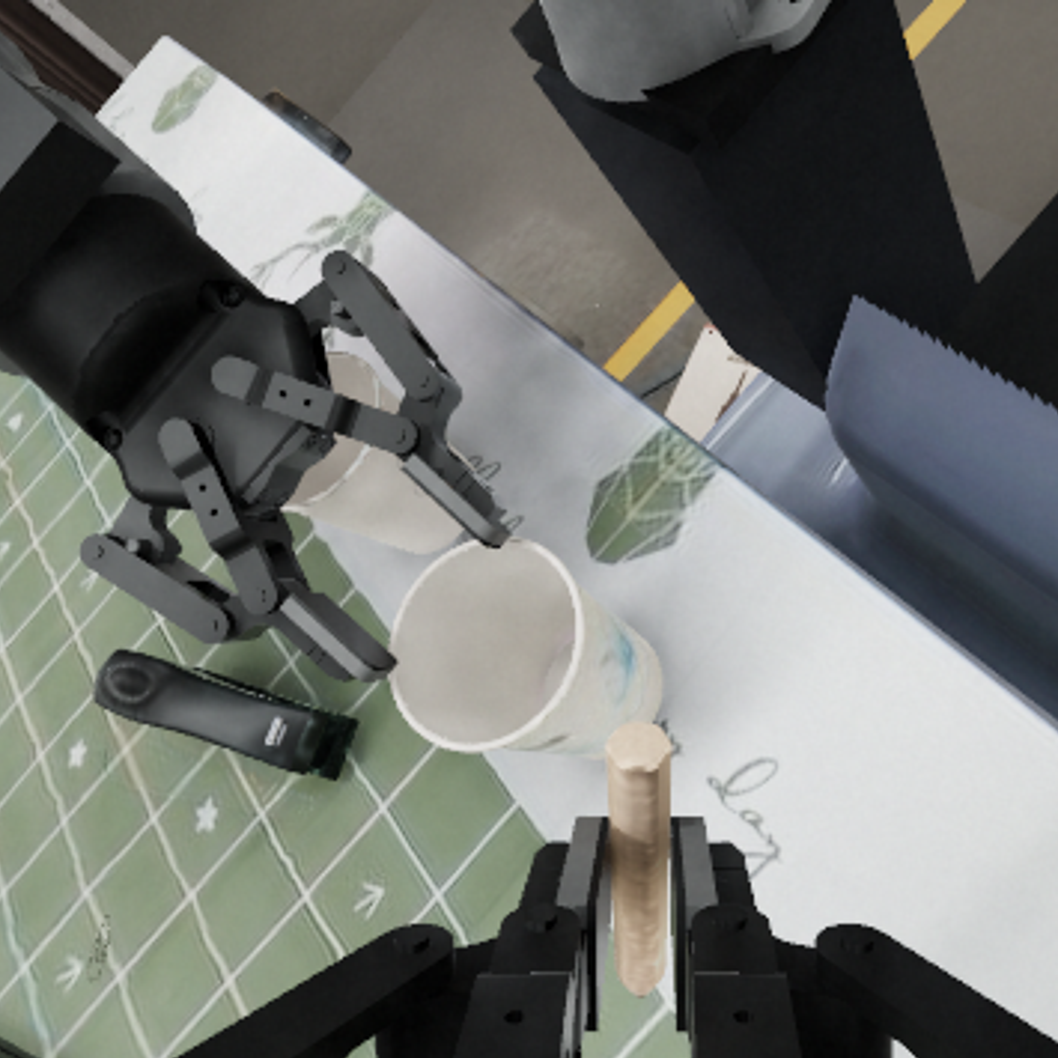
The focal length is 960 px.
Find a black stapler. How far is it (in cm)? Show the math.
Position in the image: (201, 716)
Endpoints: (98, 672), (348, 752)
Apparent size = sqrt((348 - 98)^2 + (752 - 672)^2) = 262 px
True size: about 12.1 cm
Depth = focal length * true size / apparent size = 960 * 12.1 / 262 = 44.3 cm
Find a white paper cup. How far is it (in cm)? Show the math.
Position in the image: (484, 624)
Endpoints: (390, 637), (655, 654)
Apparent size = sqrt((655 - 390)^2 + (654 - 637)^2) = 266 px
True size: about 9.7 cm
Depth = focal length * true size / apparent size = 960 * 9.7 / 266 = 35.0 cm
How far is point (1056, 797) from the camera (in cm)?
29.7
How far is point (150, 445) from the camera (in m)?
0.320
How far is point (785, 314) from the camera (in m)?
0.590
